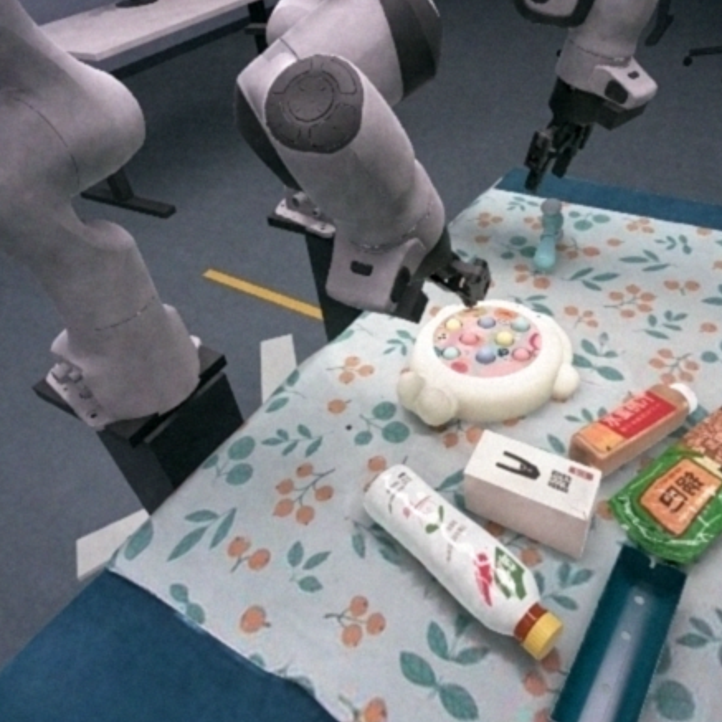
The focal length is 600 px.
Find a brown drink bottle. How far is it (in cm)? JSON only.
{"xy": [661, 420], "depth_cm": 65.3}
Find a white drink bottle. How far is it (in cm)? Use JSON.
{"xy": [468, 557], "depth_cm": 53.5}
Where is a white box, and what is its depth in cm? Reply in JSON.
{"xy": [534, 478], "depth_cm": 59.3}
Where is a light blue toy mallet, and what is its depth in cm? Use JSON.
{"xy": [554, 232], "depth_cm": 97.8}
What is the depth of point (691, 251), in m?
0.961
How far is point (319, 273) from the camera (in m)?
1.181
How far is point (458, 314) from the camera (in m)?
0.814
